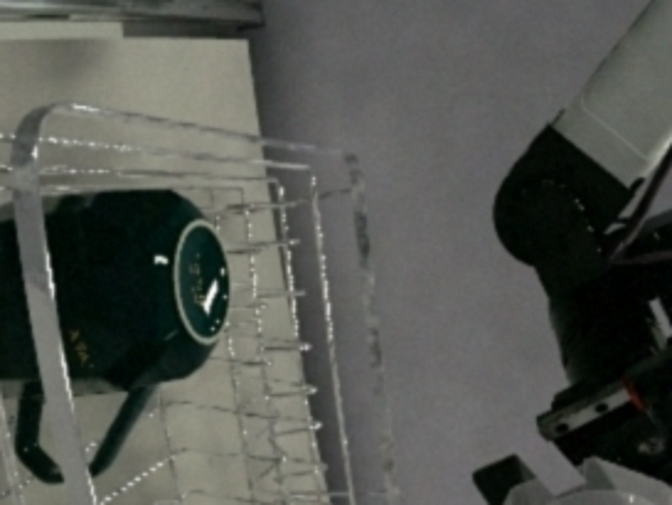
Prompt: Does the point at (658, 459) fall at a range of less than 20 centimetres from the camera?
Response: No.

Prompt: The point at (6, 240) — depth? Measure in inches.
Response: 10.9 inches.

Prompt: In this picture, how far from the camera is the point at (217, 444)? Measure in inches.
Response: 22.7 inches.

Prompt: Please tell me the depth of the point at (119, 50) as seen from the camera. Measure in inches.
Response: 19.2 inches.

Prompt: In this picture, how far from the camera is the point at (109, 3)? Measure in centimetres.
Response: 47.1 centimetres.

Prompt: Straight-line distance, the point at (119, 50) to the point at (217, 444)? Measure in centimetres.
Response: 29.7 centimetres.

